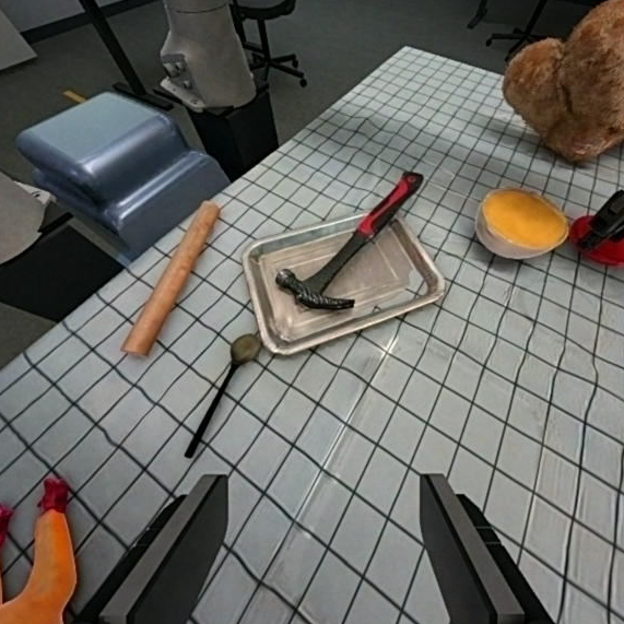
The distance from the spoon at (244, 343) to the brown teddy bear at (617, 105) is 26 inches.
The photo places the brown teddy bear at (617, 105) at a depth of 12 inches.
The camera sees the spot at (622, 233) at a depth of 12 inches.
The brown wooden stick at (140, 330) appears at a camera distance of 12 inches.
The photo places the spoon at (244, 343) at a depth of 12 inches.
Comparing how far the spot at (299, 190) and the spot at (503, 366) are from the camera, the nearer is the spot at (503, 366).
